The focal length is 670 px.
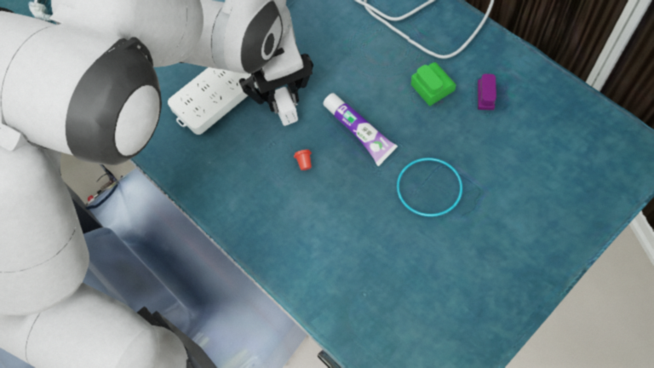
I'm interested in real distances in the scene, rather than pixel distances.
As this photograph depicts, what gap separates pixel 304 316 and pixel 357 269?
0.399ft

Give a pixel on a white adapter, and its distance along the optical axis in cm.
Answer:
[283, 109], 121.5 cm

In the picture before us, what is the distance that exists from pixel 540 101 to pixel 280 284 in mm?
601

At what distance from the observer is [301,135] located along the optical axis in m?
1.28

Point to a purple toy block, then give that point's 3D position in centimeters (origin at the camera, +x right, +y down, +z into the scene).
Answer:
(488, 99), at (30.2, -15.9, 125.6)

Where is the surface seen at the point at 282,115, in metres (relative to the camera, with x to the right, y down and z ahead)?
(-0.081, -0.125, 1.220)

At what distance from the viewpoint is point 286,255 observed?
3.889 feet

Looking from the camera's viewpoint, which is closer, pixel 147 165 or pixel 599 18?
pixel 147 165

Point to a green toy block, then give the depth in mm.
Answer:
(431, 86), 1251 mm

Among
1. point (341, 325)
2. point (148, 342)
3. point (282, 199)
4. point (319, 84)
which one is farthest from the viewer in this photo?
point (319, 84)

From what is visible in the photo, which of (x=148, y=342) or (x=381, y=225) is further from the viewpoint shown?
(x=381, y=225)

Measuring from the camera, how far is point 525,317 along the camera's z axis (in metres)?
1.11

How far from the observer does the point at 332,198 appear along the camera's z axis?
1.23 m

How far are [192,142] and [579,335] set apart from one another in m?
1.13

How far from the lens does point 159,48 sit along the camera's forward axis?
696 mm

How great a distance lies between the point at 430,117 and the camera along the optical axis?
128.2 cm

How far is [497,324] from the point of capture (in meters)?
1.11

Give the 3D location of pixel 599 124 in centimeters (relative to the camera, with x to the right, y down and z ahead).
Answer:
(51.0, -11.1, 125.3)

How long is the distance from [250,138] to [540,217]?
1.815 ft

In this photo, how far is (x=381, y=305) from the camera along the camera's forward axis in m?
1.14
